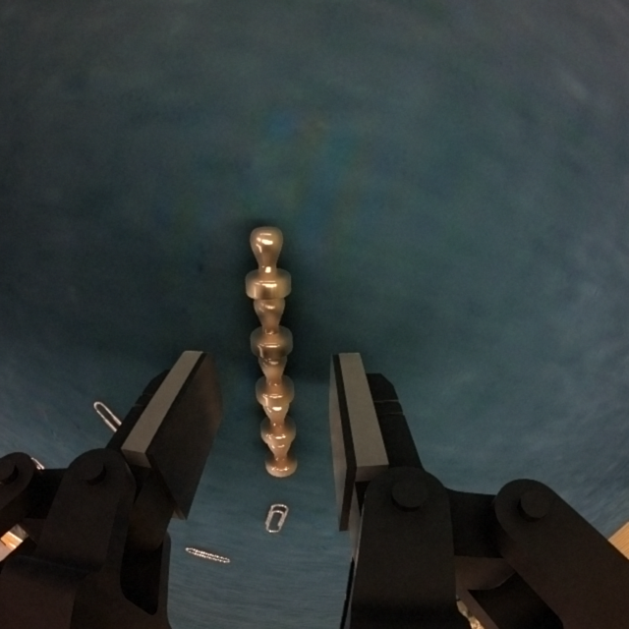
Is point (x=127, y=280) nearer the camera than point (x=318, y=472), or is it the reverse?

Point (x=127, y=280) is closest.

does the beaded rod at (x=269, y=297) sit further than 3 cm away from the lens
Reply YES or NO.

YES

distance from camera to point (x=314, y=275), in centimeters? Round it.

Depth: 8 cm.

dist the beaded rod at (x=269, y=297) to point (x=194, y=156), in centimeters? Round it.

Estimated: 4 cm.

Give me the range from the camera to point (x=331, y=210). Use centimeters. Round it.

Roughly 8 cm.

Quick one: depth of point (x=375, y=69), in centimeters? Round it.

The depth is 6 cm.

